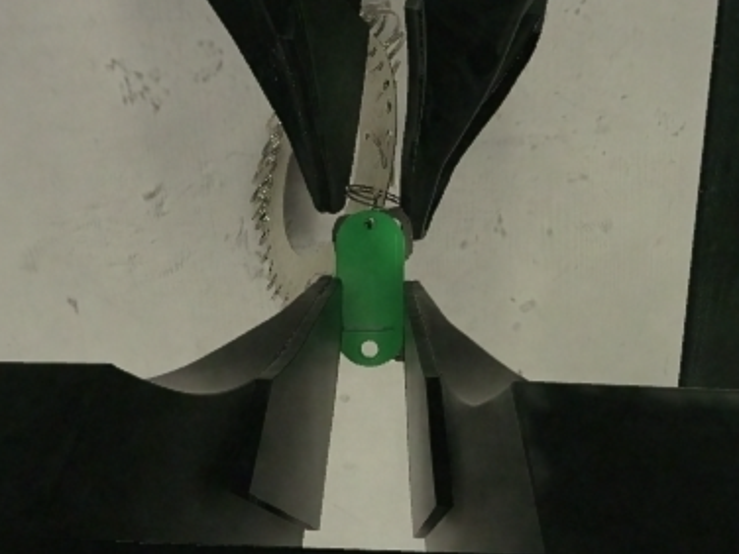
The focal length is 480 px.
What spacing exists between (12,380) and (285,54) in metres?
0.105

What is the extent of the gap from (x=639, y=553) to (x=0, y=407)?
0.143 ft

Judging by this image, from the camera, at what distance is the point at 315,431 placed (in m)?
0.111

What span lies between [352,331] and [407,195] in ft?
0.151

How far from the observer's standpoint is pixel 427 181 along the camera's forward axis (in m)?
0.141

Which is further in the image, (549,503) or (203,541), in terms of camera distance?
(203,541)

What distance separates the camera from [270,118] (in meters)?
0.294

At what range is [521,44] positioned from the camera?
133 mm

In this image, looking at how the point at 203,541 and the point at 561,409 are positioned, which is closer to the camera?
the point at 561,409

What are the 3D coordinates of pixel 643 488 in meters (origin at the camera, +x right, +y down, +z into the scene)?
(0.018, 0.013, 0.031)

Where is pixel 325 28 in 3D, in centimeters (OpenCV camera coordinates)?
(-1.2, -7.0, 13.1)

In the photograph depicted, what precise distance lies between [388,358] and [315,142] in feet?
0.232

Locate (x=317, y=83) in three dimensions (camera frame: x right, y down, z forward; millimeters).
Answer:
(-15, -56, 134)

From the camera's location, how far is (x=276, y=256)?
0.274 meters

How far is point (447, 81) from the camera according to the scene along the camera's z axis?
10.9 centimetres

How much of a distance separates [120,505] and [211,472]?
0.020m

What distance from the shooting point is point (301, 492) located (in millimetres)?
99

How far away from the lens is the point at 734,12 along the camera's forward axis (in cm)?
27.3

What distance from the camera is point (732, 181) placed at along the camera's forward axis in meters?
0.302
